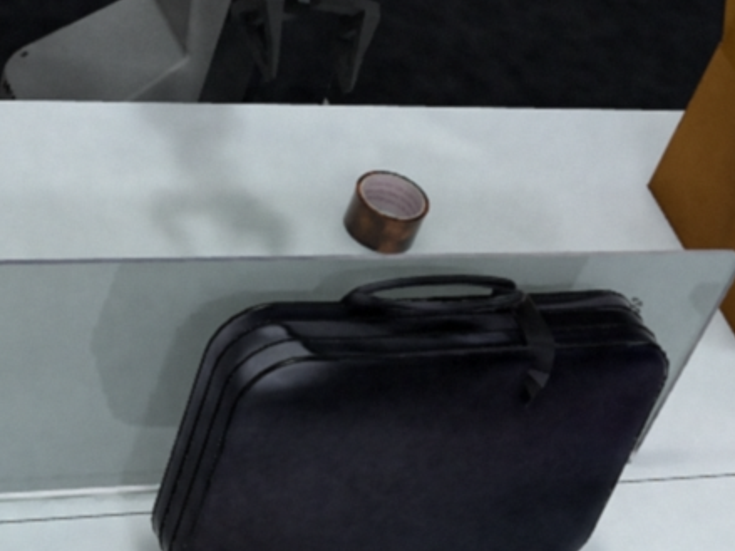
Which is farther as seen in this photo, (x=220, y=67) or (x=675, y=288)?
(x=220, y=67)

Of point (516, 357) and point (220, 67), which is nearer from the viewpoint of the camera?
point (516, 357)

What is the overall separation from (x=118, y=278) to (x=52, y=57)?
1323 millimetres

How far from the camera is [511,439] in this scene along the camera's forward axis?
2.097 m

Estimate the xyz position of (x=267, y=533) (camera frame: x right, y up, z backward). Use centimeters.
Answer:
(-8.9, -22.9, -204.7)

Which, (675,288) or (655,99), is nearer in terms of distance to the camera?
(675,288)

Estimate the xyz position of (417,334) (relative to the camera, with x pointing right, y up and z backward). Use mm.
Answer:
(43, -51, -2002)

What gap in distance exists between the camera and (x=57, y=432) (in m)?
2.085

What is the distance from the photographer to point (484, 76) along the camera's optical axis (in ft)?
13.971

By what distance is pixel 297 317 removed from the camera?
6.477 feet

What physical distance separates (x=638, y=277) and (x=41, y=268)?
60.6 centimetres

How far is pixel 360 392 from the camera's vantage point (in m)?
1.974

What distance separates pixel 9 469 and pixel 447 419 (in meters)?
0.405

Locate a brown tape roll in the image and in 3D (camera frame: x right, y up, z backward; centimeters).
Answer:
(385,233), at (2.0, 4.6, -255.1)

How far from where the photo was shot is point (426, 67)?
4220 millimetres

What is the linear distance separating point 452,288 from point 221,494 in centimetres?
30.6

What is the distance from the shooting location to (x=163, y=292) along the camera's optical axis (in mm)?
2001

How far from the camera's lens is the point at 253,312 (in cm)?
196.8

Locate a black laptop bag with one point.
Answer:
(302, 479)
